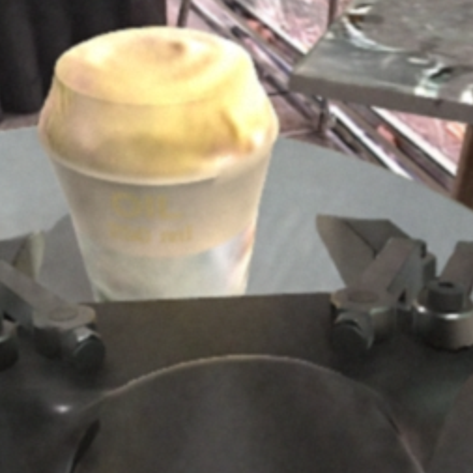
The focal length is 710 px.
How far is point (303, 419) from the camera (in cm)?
7.8
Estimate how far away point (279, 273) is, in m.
0.284
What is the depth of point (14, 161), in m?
0.366
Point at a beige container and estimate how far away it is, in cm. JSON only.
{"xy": [157, 208], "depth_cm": 20.9}
